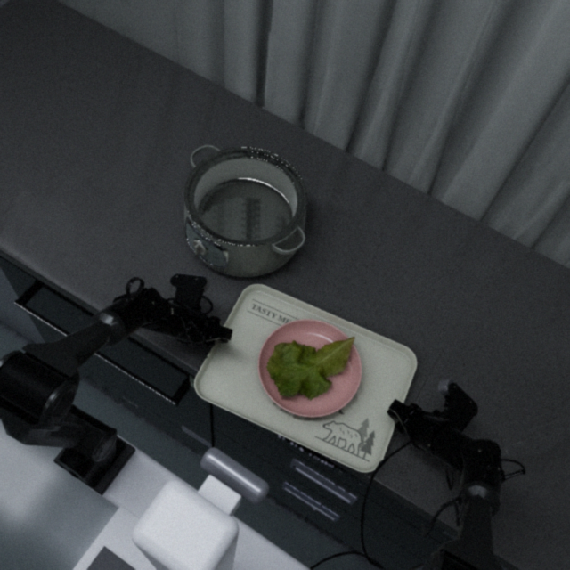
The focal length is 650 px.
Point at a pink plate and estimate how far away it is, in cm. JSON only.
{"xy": [292, 330], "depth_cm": 128.5}
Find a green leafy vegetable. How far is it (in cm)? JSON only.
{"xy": [305, 365], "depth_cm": 124.8}
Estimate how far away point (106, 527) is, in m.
1.17
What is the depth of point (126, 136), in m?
1.51
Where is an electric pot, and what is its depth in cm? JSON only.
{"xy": [228, 198], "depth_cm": 137.8}
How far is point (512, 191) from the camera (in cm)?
135.9
